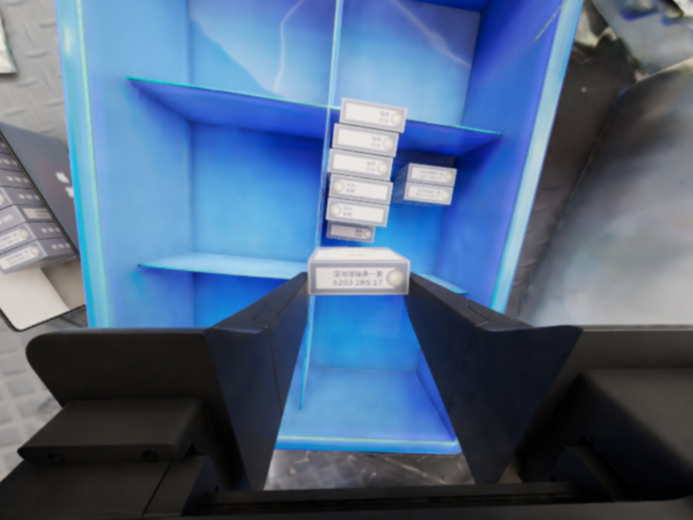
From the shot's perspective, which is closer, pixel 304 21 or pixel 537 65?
pixel 537 65

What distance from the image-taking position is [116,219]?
16.2cm

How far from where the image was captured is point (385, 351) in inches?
11.43

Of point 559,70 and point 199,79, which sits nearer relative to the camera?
point 559,70

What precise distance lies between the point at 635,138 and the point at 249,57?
14.89 inches

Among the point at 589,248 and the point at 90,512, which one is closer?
the point at 90,512

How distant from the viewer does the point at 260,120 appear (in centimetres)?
20.7

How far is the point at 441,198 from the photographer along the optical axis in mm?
212

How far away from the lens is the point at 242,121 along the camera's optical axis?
214 mm

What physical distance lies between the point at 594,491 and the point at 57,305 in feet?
1.379

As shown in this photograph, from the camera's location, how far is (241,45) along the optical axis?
218mm

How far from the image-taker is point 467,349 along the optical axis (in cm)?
6.4

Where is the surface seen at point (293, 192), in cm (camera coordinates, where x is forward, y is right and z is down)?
(24.7, -5.8, -7.4)

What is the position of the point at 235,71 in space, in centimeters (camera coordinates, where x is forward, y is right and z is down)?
(22.2, -10.9, -18.6)

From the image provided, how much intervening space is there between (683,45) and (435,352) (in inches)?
15.14

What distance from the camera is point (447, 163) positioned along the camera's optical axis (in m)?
0.251

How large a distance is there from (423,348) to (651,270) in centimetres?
22.7
